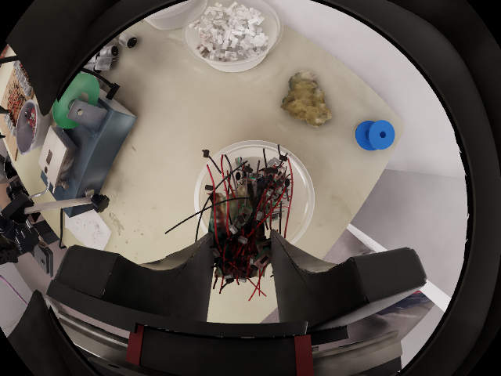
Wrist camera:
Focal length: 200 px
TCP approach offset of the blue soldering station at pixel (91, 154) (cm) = 9.4
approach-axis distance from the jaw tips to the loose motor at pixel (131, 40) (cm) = 24.5
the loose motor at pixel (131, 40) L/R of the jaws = left
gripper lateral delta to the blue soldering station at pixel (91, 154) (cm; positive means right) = -20.4
